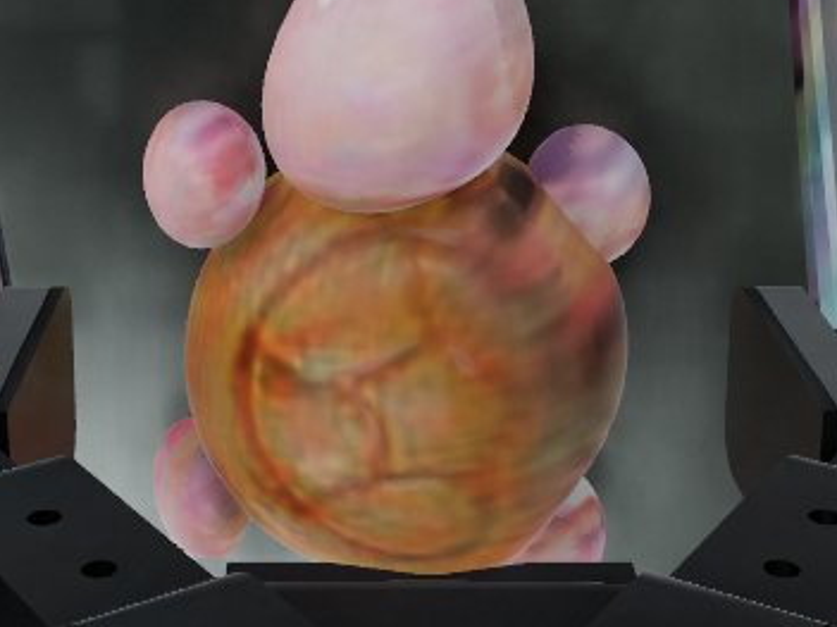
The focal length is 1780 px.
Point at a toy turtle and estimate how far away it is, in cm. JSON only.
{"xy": [399, 306], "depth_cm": 18.5}
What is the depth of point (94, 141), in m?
0.209
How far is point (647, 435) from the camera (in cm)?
21.7
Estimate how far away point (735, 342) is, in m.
0.196
